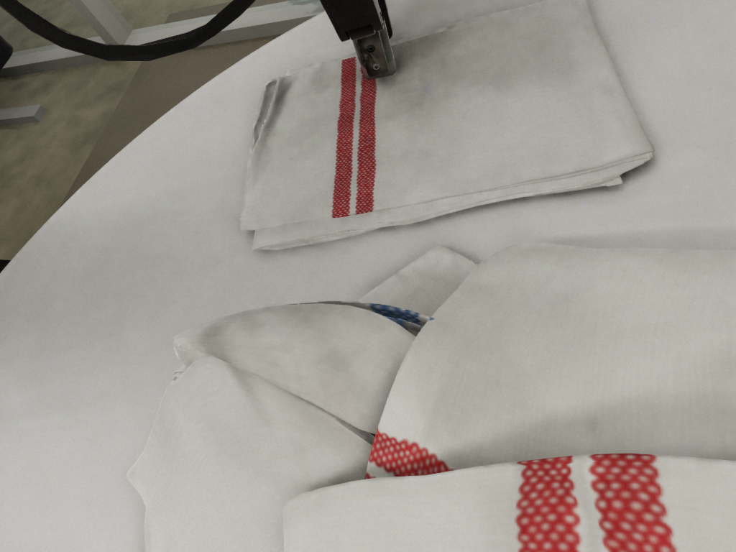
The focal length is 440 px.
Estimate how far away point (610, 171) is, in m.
0.213
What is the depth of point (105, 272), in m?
0.294
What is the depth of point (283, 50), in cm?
35.4
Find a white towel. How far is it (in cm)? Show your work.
Pixel: (387, 134)
Edges: (248, 157), (622, 84)
Size in pixels = √((622 − 248)² + (157 − 84)²) = 381 px
Real size ≈ 22.4 cm
Depth = focal length × real size / size in pixels = 440 × 22.4 / 381 = 25.9 cm
